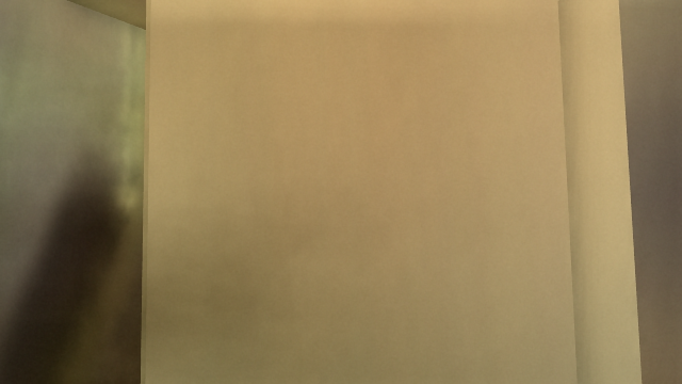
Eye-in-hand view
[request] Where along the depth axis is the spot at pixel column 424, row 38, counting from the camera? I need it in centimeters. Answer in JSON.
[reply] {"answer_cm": 7.5}
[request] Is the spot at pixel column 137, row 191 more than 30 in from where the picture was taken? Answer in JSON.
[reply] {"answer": false}
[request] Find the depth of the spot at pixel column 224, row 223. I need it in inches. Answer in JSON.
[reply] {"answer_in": 2.9}
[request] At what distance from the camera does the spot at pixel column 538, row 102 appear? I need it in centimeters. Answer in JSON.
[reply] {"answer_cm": 7.3}
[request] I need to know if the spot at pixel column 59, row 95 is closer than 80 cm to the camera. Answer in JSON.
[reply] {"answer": true}
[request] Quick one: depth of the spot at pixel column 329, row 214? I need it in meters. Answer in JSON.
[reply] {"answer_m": 0.073}
